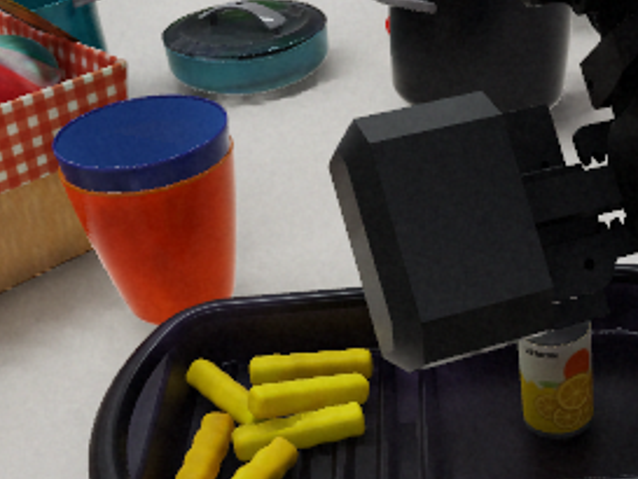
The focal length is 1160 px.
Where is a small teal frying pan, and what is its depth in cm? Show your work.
Pixel: (269, 75)
Endpoints: (173, 74), (327, 54)
Apparent size = sqrt((327 - 173)^2 + (74 - 54)^2) = 155 px
Real size ≈ 10.4 cm
Distance from the camera = focal length * real size / apparent size = 1160 * 10.4 / 155 = 77.8 cm
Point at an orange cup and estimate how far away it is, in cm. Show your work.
Pixel: (164, 276)
Endpoints: (93, 248), (235, 221)
Apparent size = sqrt((235 - 93)^2 + (248 - 221)^2) = 145 px
Real size ≈ 6.4 cm
Distance from the camera = focal length * real size / apparent size = 1160 * 6.4 / 145 = 51.2 cm
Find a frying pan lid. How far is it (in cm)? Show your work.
Pixel: (300, 19)
Endpoints: (166, 30), (321, 30)
Apparent size = 321 - 166 = 155 px
Real size ≈ 11.0 cm
Distance from the camera = focal length * real size / apparent size = 1160 * 11.0 / 155 = 82.3 cm
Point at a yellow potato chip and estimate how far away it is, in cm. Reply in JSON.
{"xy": [213, 426], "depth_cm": 46.0}
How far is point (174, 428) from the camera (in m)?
0.471
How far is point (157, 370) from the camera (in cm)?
47.9
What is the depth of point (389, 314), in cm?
26.9
